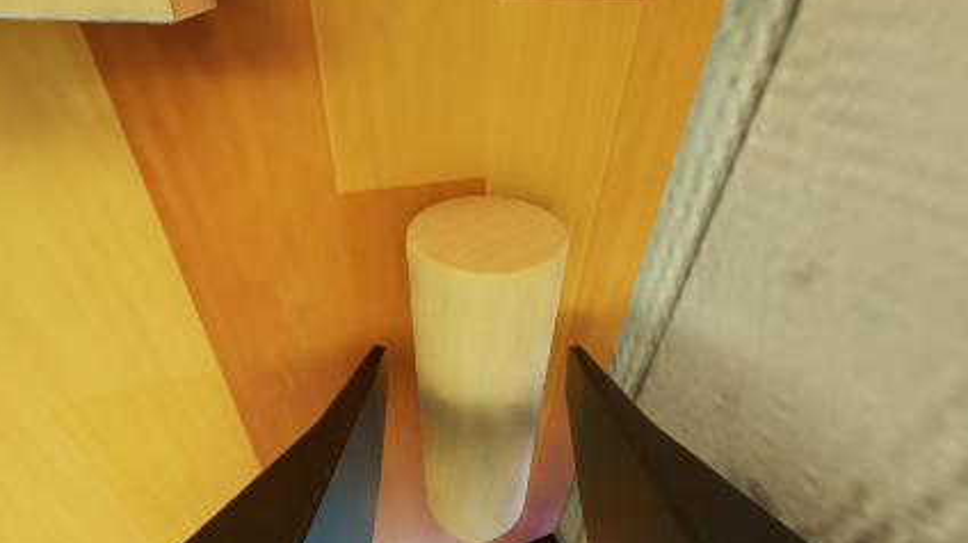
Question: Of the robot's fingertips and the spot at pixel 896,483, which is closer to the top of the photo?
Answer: The robot's fingertips.

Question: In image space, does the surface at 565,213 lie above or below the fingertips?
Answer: Above.

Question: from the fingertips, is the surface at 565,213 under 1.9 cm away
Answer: No.

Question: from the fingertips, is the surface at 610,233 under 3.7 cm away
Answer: No.

